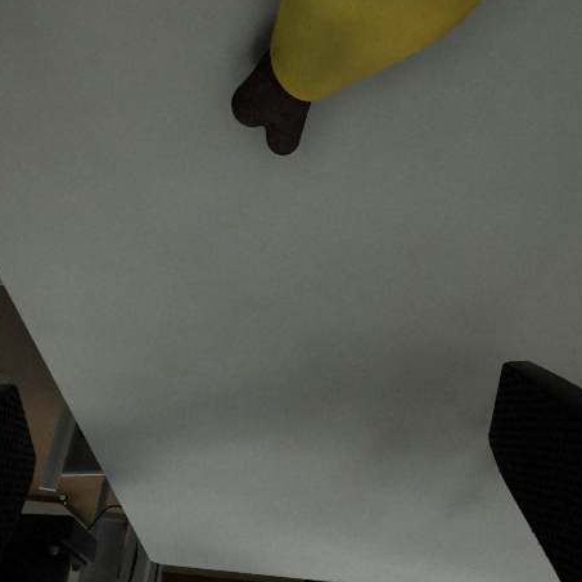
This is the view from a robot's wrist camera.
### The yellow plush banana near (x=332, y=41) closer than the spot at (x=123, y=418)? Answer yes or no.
Yes.

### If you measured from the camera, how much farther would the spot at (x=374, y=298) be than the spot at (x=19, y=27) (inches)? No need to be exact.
4in.

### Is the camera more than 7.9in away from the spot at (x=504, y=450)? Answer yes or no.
No.

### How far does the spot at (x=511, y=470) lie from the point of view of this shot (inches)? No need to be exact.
5in.

